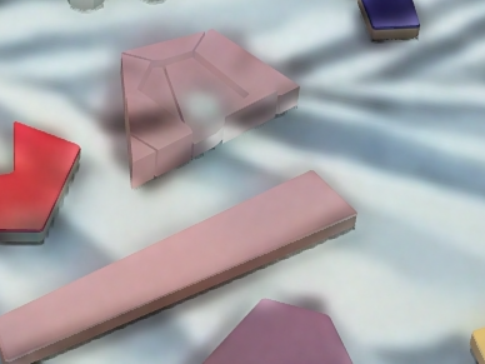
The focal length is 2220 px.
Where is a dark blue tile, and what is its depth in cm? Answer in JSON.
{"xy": [383, 4], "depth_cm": 43.2}
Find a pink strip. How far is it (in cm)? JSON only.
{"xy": [81, 307], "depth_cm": 37.2}
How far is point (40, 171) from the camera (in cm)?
39.3
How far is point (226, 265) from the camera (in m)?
0.381
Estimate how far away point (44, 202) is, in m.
0.388
